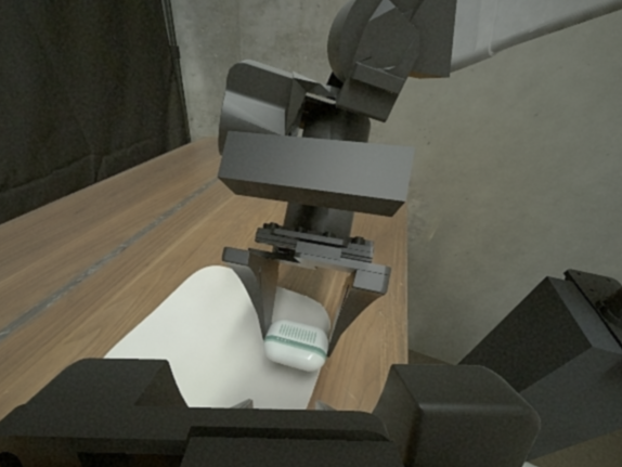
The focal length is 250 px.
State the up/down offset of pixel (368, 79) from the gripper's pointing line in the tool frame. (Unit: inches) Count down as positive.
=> -7.1
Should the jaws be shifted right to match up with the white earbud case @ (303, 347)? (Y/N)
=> Y
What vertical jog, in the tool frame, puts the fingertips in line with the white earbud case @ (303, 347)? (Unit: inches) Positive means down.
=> +0.9
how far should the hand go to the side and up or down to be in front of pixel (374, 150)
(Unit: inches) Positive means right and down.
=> +1.6, -5.4
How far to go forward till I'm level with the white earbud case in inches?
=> 3.2
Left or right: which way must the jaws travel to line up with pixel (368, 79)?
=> right
